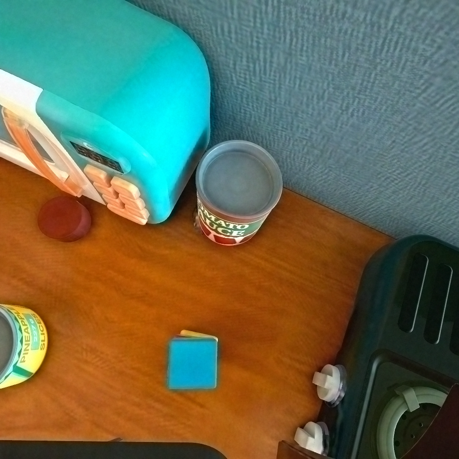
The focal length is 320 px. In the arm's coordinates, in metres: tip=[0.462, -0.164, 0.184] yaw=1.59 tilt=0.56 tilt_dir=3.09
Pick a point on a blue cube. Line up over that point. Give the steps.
Blue cube: at (191, 363)
Going straight down, the gripper lands at: (197, 384)
Gap right in the picture ≈ -0.006 m
Gap up in the picture ≈ 0.026 m
Picture right, in the arm's axes = (cos(yaw), sin(yaw)) = (cos(1.59), sin(1.59)) = (-0.019, 1.000)
Picture up, in the arm's axes = (-sin(yaw), cos(yaw)) = (-1.000, -0.019)
Move = gap right × picture right + gap up × picture up = -0.006 × (-0.019, 1.000) + 0.026 × (-1.000, -0.019) = (-0.026, -0.006) m
Target = tip + move = (0.462, -0.164) + (-0.026, -0.006) = (0.436, -0.170) m
Length of the move = √((-0.026)² + (-0.006)²) = 0.027 m
Lined up already (within 0.02 m)? 0.027 ≥ 0.02, so no
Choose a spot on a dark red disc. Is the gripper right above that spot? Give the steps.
Dark red disc: at (62, 219)
Going straight down, the gripper lands at: (197, 384)
Gap right in the picture ≈ -0.129 m
Gap up in the picture ≈ 0.137 m
Picture right, in the arm's axes = (cos(yaw), sin(yaw)) = (cos(1.59), sin(1.59)) = (-0.019, 1.000)
Picture up, in the arm's axes = (-sin(yaw), cos(yaw)) = (-1.000, -0.019)
Move = gap right × picture right + gap up × picture up = -0.129 × (-0.019, 1.000) + 0.137 × (-1.000, -0.019) = (-0.135, -0.132) m
Target = tip + move = (0.462, -0.164) + (-0.135, -0.132) = (0.327, -0.296) m
Length of the move = √((-0.135)² + (-0.132)²) = 0.189 m
Lined up (within 0.02 m)? 0.189 ≥ 0.02, so no
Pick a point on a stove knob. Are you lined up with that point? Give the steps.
Stove knob: at (325, 386)
Going straight down, the gripper lands at: (197, 384)
Gap right in the picture ≈ 0.104 m
Gap up in the picture ≈ 0.005 m
Picture right, in the arm's axes = (cos(yaw), sin(yaw)) = (cos(1.59), sin(1.59)) = (-0.019, 1.000)
Picture up, in the arm's axes = (-sin(yaw), cos(yaw)) = (-1.000, -0.019)
Move = gap right × picture right + gap up × picture up = 0.104 × (-0.019, 1.000) + 0.005 × (-1.000, -0.019) = (-0.007, 0.104) m
Target = tip + move = (0.462, -0.164) + (-0.007, 0.104) = (0.455, -0.060) m
Length of the move = √((-0.007)² + 0.104²) = 0.104 m
Lined up (within 0.02 m)? 0.104 ≥ 0.02, so no
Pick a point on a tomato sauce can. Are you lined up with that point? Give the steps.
Tomato sauce can: at (243, 181)
Going straight down, the gripper lands at: (197, 384)
Gap right in the picture ≈ 0.027 m
Gap up in the picture ≈ 0.163 m
Picture right, in the arm's axes = (cos(yaw), sin(yaw)) = (cos(1.59), sin(1.59)) = (-0.019, 1.000)
Picture up, in the arm's axes = (-sin(yaw), cos(yaw)) = (-1.000, -0.019)
Move = gap right × picture right + gap up × picture up = 0.027 × (-0.019, 1.000) + 0.163 × (-1.000, -0.019) = (-0.164, 0.024) m
Target = tip + move = (0.462, -0.164) + (-0.164, 0.024) = (0.298, -0.140) m
Length of the move = √((-0.164)² + 0.024²) = 0.166 m
Lined up (within 0.02 m)? 0.166 ≥ 0.02, so no
